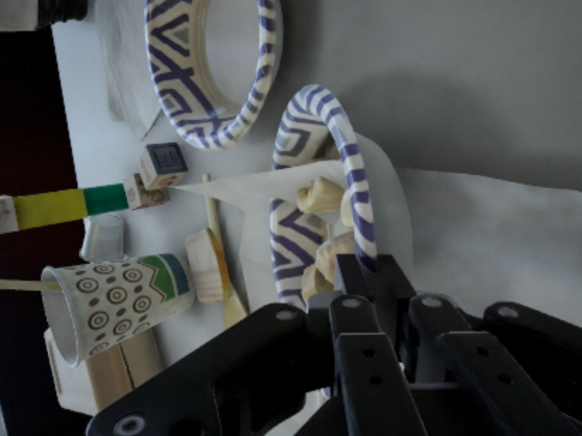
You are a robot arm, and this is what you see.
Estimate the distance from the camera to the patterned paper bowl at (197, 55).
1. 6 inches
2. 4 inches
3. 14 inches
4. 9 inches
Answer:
3.
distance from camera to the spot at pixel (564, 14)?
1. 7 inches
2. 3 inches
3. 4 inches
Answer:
1.
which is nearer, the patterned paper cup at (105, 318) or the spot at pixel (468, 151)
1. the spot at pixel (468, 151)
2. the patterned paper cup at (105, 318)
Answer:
1.
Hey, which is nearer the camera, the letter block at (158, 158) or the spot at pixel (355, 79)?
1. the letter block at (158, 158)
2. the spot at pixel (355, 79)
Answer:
2.
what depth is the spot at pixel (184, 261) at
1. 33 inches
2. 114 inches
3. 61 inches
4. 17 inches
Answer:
4.
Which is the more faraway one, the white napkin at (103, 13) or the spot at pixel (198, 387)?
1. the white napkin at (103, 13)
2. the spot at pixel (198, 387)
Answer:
1.
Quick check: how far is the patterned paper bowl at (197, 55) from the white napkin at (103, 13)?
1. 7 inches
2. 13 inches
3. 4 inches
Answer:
1.
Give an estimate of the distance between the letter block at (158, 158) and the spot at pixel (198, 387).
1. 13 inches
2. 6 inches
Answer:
1.
